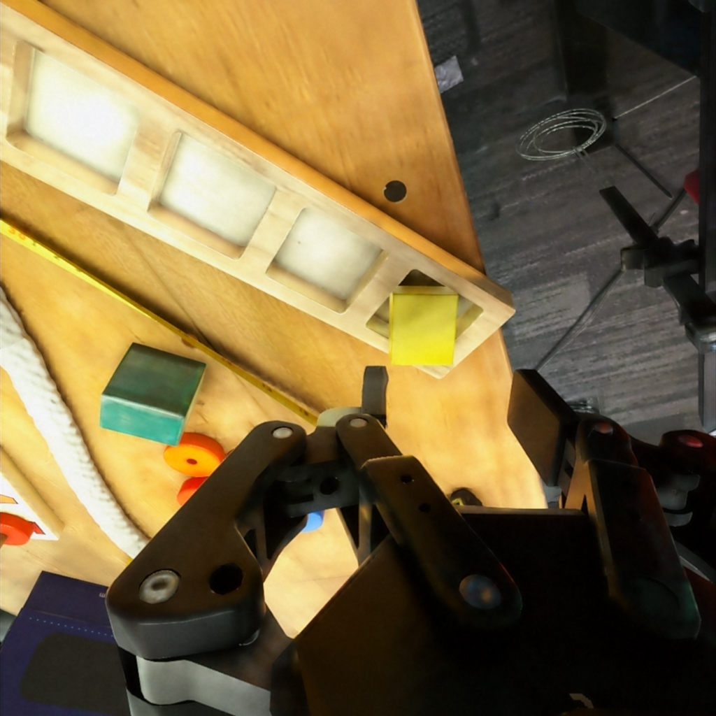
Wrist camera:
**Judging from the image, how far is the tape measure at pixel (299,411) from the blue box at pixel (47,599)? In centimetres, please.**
37.4 cm

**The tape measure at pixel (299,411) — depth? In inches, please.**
10.5 in

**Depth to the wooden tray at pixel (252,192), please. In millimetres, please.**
194 mm

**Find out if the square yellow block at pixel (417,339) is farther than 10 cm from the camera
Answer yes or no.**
yes

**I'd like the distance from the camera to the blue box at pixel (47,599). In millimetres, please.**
454 mm

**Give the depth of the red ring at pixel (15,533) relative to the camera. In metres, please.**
0.365 m

